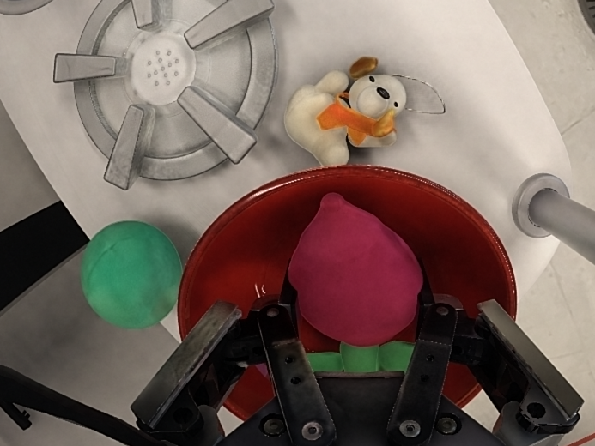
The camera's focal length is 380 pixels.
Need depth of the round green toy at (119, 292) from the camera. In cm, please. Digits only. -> 18.4
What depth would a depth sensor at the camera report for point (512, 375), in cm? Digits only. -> 10.7
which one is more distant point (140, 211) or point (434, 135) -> point (140, 211)
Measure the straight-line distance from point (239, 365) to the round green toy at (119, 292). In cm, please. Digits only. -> 8.4
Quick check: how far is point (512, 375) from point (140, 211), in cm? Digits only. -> 22.5
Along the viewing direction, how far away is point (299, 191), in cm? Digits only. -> 16.5
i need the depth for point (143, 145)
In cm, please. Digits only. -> 20.5
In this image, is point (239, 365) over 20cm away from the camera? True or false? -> false
